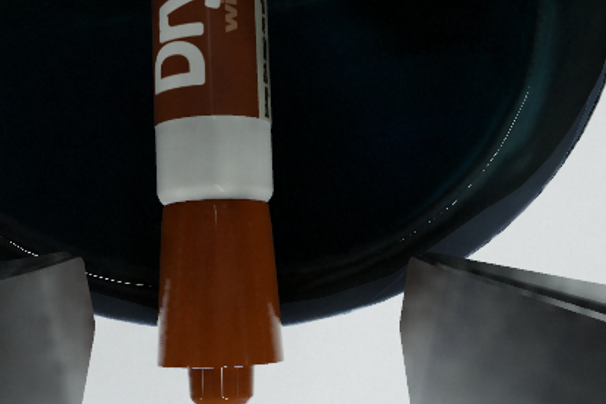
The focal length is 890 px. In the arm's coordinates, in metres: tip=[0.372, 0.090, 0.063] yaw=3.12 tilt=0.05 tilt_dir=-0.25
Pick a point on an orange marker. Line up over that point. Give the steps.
Orange marker: at (192, 35)
Going straight down, the gripper lands at: (264, 70)
Error right in the image ≈ -0.010 m
Error up in the image ≈ 0.006 m
Image right, in the arm's axes = (cos(yaw), sin(yaw)) = (cos(3.12), sin(3.12)) = (-1.000, 0.022)
Image up, in the arm's axes = (-sin(yaw), cos(yaw)) = (-0.022, -1.000)
Move = error right × image right + error up × image up = -0.010 × (-1.000, 0.022) + 0.006 × (-0.022, -1.000) = (0.010, -0.006) m
Target = tip + move = (0.372, 0.090) + (0.010, -0.006) = (0.382, 0.084) m
Distance to move = √(0.010² + (-0.006)²) = 0.012 m
Already lined up (within 0.02 m)? 0.012 < 0.02, so yes
